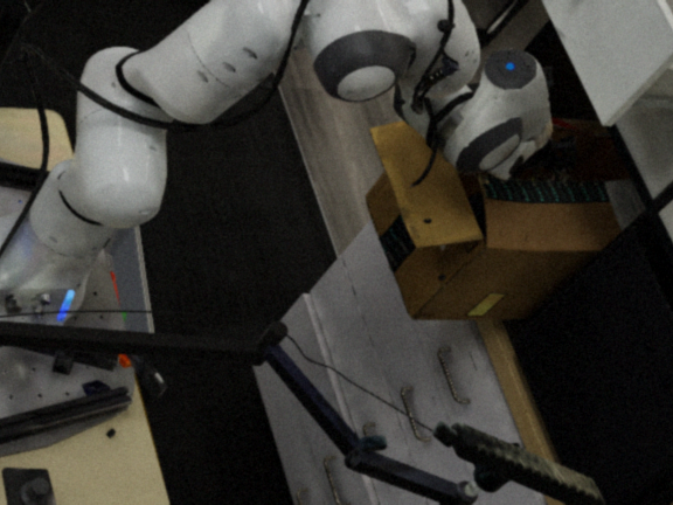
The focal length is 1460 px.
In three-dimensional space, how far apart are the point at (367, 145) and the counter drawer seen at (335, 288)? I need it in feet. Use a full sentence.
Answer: Taking depth into account, the point at (367, 145) and the counter drawer seen at (335, 288) are 3.5 ft apart.
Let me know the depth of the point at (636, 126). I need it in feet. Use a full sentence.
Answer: Along the camera's viewing axis, the point at (636, 126) is 7.1 ft out.
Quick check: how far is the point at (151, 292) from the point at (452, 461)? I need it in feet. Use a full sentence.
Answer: Taking depth into account, the point at (151, 292) and the point at (452, 461) are 3.2 ft apart.
